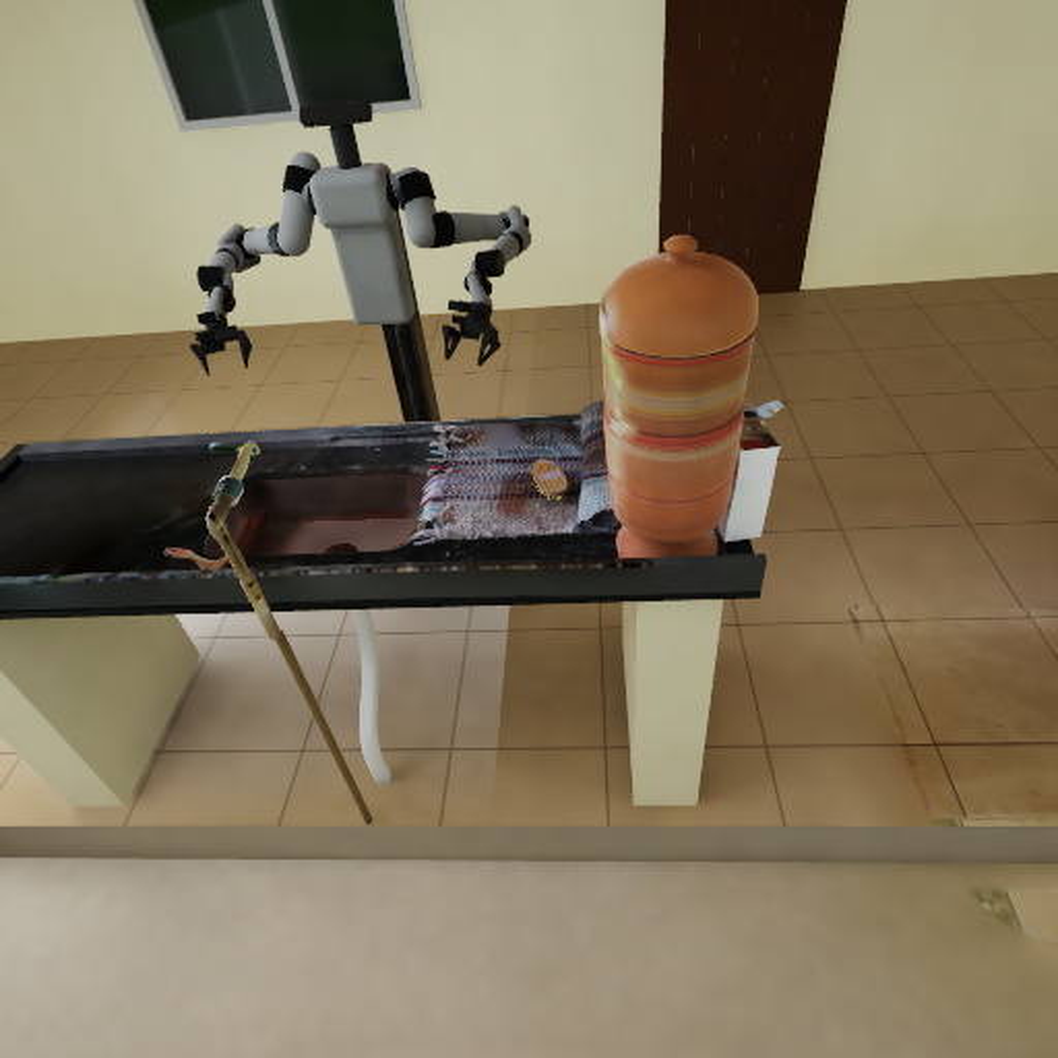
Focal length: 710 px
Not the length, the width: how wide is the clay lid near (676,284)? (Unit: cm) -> 22.0 cm wide.
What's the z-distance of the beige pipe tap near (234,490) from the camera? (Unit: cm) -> 123.0 cm from the camera.
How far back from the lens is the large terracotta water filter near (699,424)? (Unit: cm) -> It's about 107.9 cm away.
